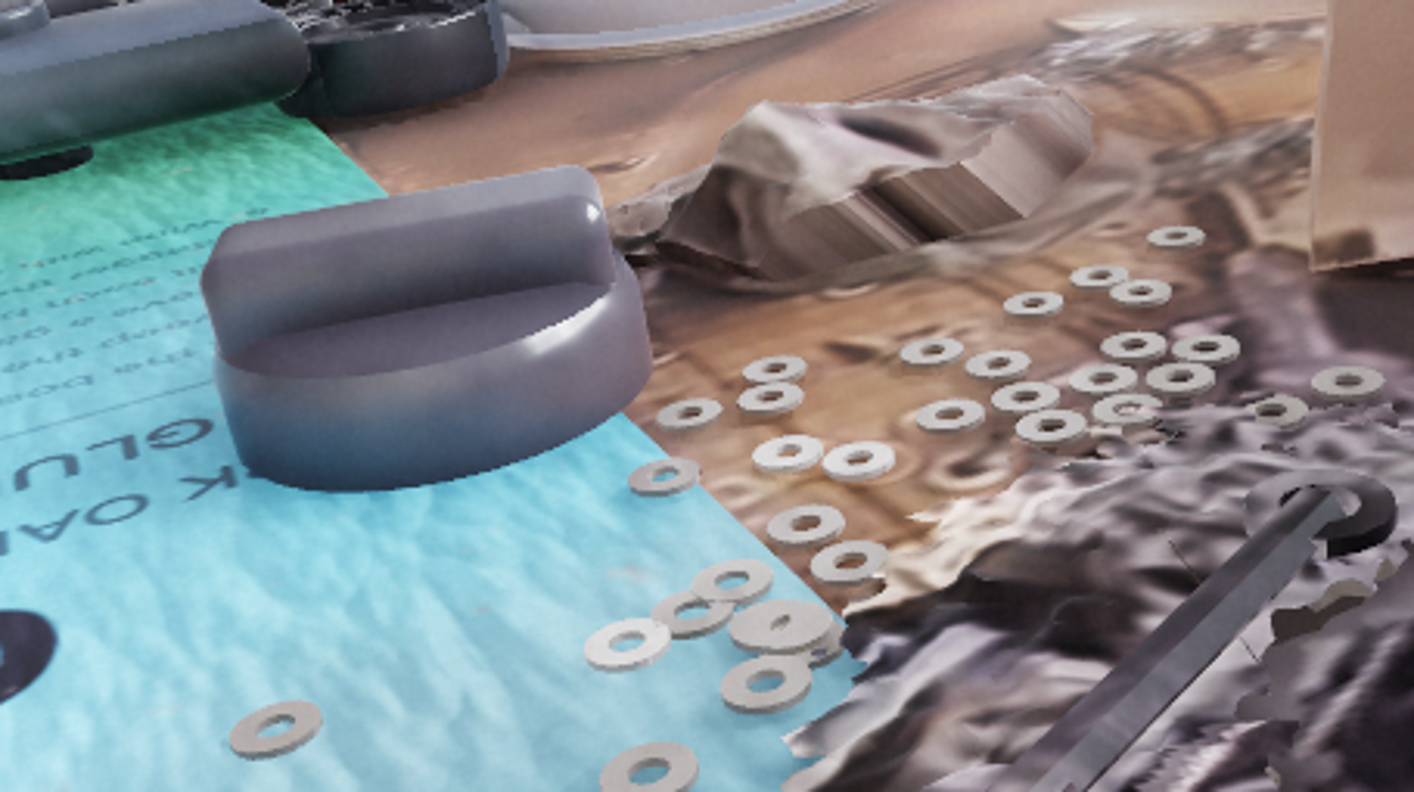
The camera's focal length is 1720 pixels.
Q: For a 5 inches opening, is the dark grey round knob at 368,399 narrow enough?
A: Yes.
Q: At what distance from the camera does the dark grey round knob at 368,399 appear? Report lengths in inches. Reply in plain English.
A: The camera's distance to the dark grey round knob at 368,399 comes out to 8.9 inches.
